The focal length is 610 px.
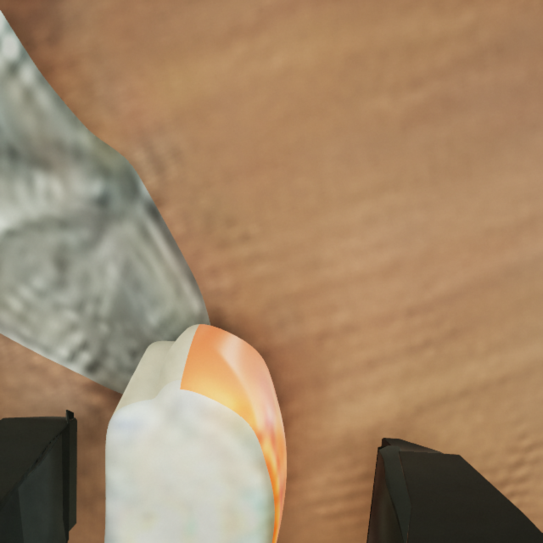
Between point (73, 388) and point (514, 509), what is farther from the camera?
point (73, 388)

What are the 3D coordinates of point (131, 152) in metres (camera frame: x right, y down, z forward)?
(-0.024, -0.020, 0.104)

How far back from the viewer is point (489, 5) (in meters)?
0.098

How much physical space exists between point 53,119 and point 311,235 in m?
0.048

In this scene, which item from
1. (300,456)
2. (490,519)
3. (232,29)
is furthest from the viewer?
(300,456)

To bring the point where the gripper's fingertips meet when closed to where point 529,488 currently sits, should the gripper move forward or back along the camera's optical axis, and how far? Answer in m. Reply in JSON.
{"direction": "forward", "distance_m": 0.018}

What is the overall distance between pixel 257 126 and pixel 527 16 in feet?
0.155

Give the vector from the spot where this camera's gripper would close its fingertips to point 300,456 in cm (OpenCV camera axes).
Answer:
(1.4, 0.1, 1.5)

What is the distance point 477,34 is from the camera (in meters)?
0.099

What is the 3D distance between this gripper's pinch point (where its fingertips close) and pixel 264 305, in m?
0.031

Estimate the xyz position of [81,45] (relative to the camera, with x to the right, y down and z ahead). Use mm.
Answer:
(-31, -37, 99)

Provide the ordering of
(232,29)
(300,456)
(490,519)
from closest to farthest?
1. (490,519)
2. (232,29)
3. (300,456)

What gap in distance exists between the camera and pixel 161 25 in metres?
0.098

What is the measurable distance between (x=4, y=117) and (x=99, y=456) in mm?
66

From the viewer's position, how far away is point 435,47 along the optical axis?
100 mm

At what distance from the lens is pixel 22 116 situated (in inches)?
3.99

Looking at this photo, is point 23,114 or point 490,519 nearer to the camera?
point 490,519

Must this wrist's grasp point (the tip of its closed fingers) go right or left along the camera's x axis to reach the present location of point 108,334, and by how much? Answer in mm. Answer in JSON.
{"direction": "left", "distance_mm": 22}

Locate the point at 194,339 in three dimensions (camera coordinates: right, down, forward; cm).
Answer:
(-1.2, 1.1, 9.8)

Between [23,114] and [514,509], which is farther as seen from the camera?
[23,114]

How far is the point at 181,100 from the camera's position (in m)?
0.102

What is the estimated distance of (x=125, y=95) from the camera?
0.332ft

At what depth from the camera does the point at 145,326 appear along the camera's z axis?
111 millimetres

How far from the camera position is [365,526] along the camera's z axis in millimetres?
124

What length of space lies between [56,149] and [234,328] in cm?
4.4

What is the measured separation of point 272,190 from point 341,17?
0.030 m
